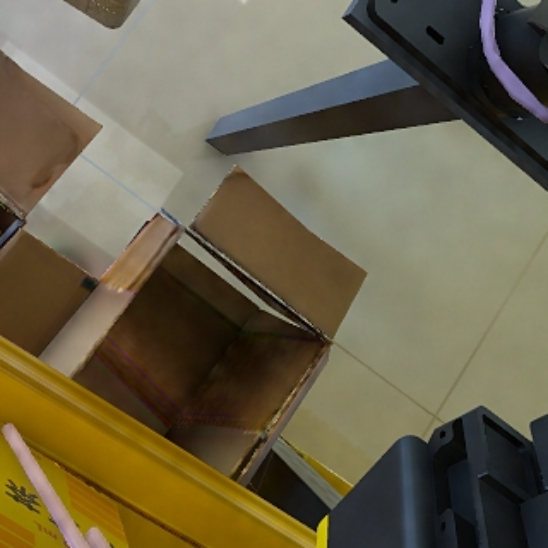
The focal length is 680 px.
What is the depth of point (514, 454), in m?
0.190
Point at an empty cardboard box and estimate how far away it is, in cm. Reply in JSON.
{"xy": [209, 351], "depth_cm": 66.3}
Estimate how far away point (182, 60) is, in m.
1.052
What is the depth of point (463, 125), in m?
1.181
